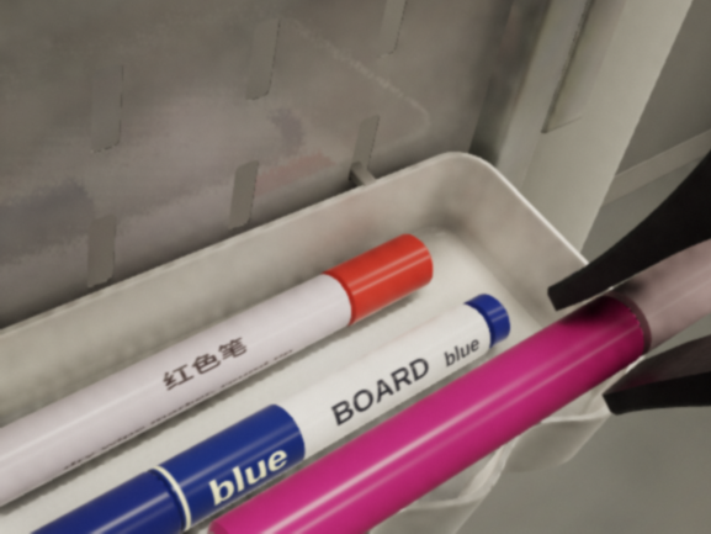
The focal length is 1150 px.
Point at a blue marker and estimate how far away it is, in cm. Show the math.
Pixel: (206, 477)
Endpoints: (319, 378), (348, 433)
Apparent span = √((348 − 319)² + (433 − 378)²) = 62 px
True span ≈ 1.5 cm
Depth = focal length × true span ÷ apparent span = 1150 × 1.5 ÷ 62 = 27.8 cm
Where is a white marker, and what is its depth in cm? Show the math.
Pixel: (226, 347)
Endpoints: (150, 356), (179, 412)
Apparent span = √((179 − 150)² + (412 − 356)²) = 63 px
True span ≈ 1.5 cm
Depth = focal length × true span ÷ apparent span = 1150 × 1.5 ÷ 63 = 27.4 cm
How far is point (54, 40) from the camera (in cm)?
21.6
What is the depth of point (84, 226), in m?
0.254
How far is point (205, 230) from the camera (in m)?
0.285
